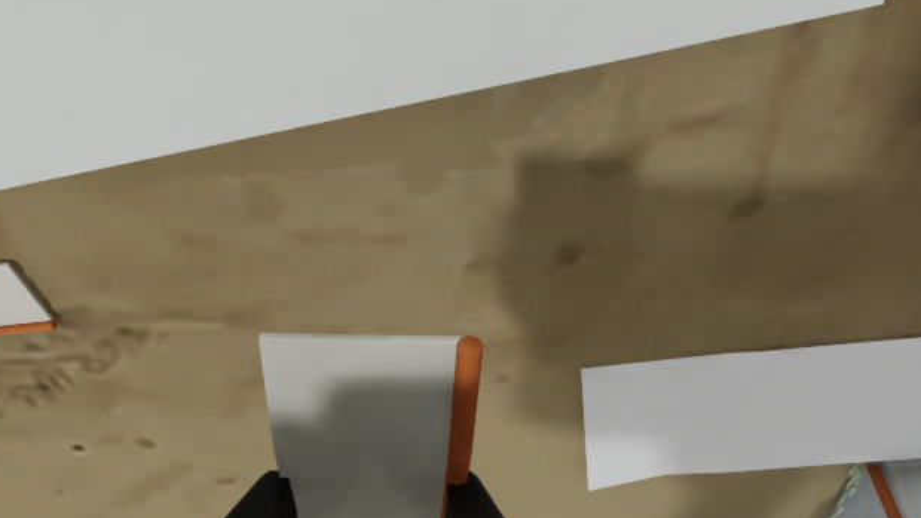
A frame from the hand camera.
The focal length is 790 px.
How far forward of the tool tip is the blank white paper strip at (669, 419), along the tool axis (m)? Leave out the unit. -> 0.089
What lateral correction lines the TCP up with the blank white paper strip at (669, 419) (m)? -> 0.070 right
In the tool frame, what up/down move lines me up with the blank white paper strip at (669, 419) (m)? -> 0.060 down
